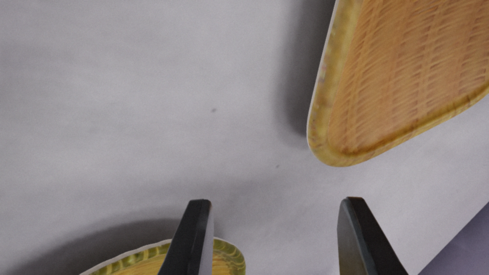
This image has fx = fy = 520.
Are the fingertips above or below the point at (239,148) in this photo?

below

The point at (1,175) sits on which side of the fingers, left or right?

left

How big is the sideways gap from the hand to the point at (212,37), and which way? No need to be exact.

0.02 meters to the left

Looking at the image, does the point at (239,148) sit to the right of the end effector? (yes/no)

no

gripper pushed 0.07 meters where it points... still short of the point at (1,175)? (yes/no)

no

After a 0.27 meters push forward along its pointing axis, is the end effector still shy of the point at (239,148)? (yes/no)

no

